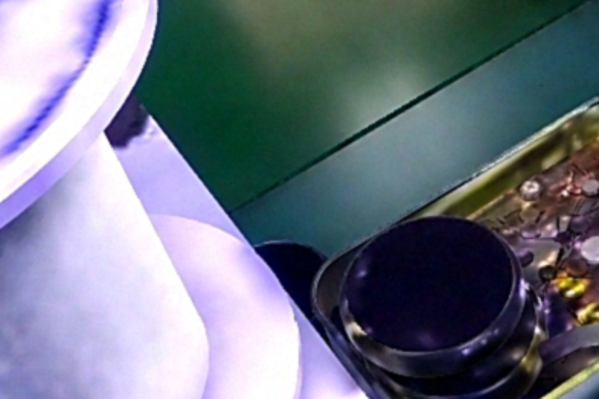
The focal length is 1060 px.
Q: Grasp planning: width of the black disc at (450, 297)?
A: ~3.6 cm
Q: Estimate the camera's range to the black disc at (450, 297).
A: ~20.5 cm
